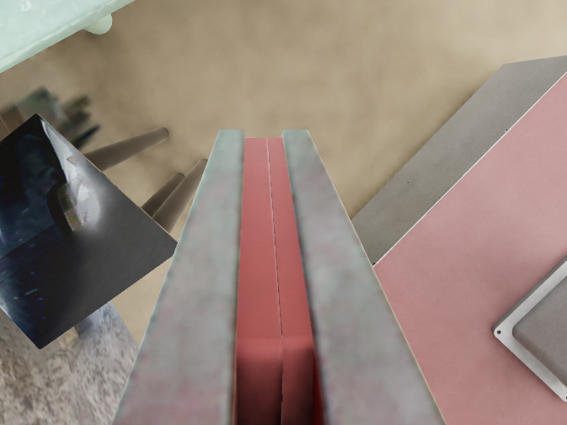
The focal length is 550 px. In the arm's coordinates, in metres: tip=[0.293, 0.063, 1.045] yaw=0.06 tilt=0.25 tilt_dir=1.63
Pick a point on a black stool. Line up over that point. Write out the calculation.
Black stool: pixel (47, 259)
Where the gripper would land: (254, 105)
Error right in the picture ≈ -0.157 m
Error up in the picture ≈ -0.107 m
Picture right, in the arm's axes = (cos(yaw), sin(yaw)) = (cos(0.06), sin(0.06)) = (0.998, 0.060)
Picture up, in the arm's axes = (-sin(yaw), cos(yaw)) = (-0.060, 0.998)
Move = error right × picture right + error up × picture up = -0.157 × (0.998, 0.060) + (-0.107) × (-0.060, 0.998) = (-0.150, -0.116) m
Target = tip + move = (0.293, 0.063) + (-0.150, -0.116) = (0.143, -0.053) m
Distance to move = √((-0.150)² + (-0.116)²) = 0.190 m
Already lined up (within 0.02 m)? 0.190 ≥ 0.02, so no
